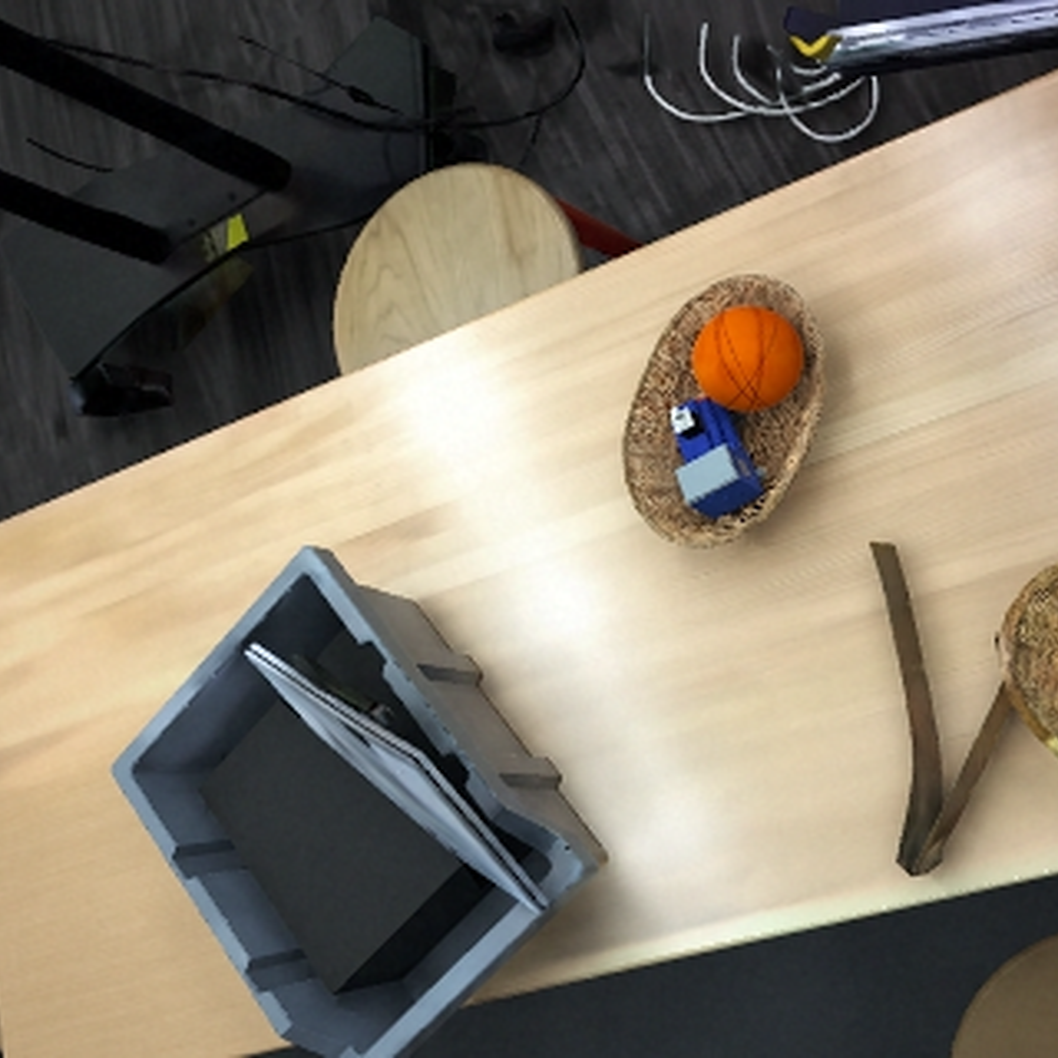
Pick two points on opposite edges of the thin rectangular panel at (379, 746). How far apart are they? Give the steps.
Physical span ≈ 28.2 cm
Opposite edges: (287, 654), (542, 909)
Apparent span = √((542 − 287)² + (909 − 654)²) = 361 px
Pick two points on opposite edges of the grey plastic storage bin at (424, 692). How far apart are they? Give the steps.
Physical span ≈ 36.3 cm
Opposite edges: (198, 664), (495, 972)
Apparent span = √((495 − 198)² + (972 − 664)²) = 428 px
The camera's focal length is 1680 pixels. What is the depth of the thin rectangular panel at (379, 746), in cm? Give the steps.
Depth = focal length × physical span / apparent span = 1680 × 28.2 / 361 = 131.2 cm
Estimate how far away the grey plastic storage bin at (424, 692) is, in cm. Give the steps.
Depth = focal length × physical span / apparent span = 1680 × 36.3 / 428 = 142.5 cm
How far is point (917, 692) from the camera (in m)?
1.291
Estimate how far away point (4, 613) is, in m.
1.773
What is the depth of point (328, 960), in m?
1.405
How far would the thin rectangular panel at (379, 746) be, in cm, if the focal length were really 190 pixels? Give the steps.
Depth = focal length × physical span / apparent span = 190 × 28.2 / 361 = 14.8 cm
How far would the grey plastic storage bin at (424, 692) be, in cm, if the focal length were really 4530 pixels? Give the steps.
Depth = focal length × physical span / apparent span = 4530 × 36.3 / 428 = 384.2 cm
